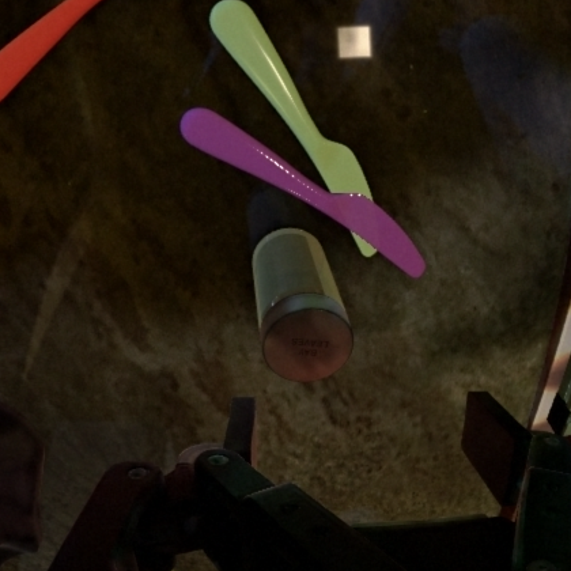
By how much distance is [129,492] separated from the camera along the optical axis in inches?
3.87

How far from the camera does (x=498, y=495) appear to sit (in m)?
0.131

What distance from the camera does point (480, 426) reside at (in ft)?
0.486

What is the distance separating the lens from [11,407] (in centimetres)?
35.6

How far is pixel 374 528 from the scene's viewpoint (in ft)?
0.299

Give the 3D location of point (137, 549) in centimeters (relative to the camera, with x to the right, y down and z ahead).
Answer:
(-3.4, 6.0, 10.5)

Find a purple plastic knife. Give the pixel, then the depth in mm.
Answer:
(394, 241), 313 mm

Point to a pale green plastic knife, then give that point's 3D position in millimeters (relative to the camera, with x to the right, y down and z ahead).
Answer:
[261, 52], at (-12, -121, 253)

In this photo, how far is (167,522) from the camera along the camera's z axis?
10.7 cm

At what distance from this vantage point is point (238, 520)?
0.095 m

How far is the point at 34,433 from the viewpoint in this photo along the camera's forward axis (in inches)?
14.39
